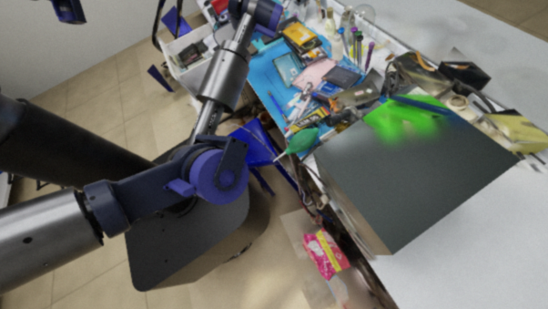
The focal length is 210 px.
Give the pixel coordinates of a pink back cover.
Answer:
[309, 76]

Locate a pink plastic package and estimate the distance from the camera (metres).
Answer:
[337, 262], 0.779 metres

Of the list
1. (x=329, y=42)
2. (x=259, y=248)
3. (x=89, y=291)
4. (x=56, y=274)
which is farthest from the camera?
(x=56, y=274)

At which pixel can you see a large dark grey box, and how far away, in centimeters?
(442, 158), 28.1 centimeters

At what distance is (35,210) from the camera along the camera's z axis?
0.228 m

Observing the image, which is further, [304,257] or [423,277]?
[304,257]

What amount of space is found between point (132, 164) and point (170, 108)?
4.538 ft

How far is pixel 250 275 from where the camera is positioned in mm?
1143

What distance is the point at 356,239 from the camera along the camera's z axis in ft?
1.411

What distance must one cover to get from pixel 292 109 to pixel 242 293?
3.332 ft

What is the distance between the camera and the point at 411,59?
510 millimetres

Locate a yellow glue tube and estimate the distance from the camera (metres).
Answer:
(323, 111), 0.584 metres

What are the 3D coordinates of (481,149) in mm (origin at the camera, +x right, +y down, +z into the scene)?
(306, -7, 269)

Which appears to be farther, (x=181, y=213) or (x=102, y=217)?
(x=181, y=213)

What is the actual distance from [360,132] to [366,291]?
3.162 ft

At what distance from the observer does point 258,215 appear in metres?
0.971

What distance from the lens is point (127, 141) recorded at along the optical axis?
1.909m

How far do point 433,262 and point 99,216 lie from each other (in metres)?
0.532

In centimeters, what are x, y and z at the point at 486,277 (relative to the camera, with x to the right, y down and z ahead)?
(39.1, 22.3, 33.6)

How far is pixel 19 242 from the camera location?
0.700 ft

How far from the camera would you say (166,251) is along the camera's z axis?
91.2cm
